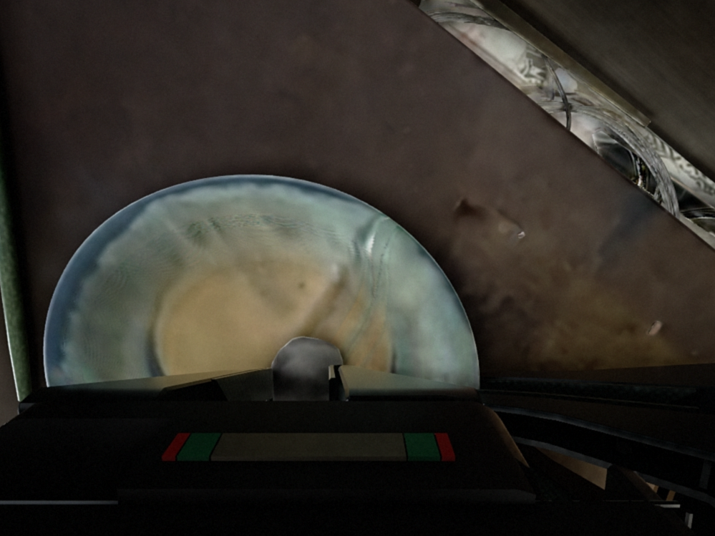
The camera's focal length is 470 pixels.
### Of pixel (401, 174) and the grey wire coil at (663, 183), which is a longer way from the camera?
The grey wire coil at (663, 183).

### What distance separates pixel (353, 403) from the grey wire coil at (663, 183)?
25.8cm.

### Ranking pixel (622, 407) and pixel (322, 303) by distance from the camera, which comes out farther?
Pixel (322, 303).

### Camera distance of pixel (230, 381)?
9.6cm.

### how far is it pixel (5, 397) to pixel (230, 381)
12.0cm.

